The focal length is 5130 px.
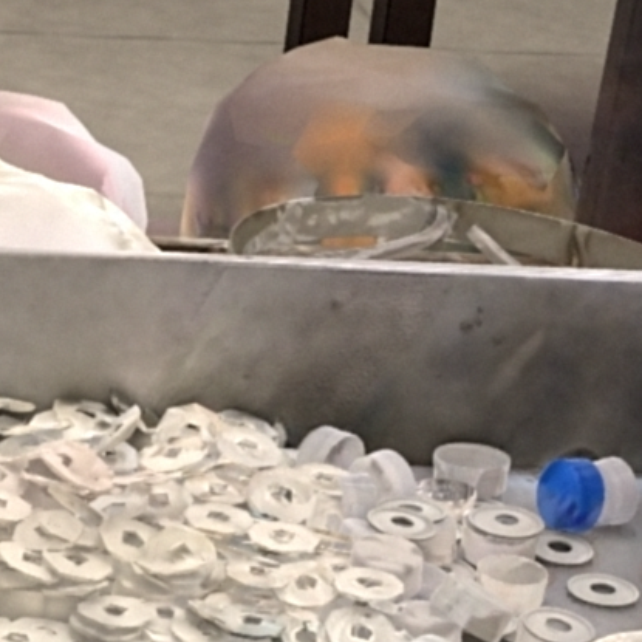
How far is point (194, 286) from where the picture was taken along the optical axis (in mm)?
4006

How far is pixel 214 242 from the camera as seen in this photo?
4.51 metres

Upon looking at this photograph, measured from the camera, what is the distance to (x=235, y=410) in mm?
4055

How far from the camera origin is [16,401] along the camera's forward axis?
157.00 inches

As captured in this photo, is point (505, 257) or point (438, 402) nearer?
point (438, 402)

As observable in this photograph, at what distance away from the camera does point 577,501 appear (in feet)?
13.09

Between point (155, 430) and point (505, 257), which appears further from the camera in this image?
point (505, 257)

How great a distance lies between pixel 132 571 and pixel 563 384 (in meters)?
0.47

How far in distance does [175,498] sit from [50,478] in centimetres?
9.8

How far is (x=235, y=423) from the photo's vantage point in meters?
4.04

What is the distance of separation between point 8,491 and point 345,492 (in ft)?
0.85

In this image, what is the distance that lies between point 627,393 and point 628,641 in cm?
73.3

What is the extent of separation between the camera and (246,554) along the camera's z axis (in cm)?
382.3

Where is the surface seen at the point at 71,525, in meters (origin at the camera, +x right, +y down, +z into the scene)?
(-0.185, 0.151, 3.804)

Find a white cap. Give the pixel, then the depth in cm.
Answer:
(481,604), 377.3 cm

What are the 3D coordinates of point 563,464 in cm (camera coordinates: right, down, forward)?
(18.9, 11.2, 400.7)

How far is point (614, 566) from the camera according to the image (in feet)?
13.06
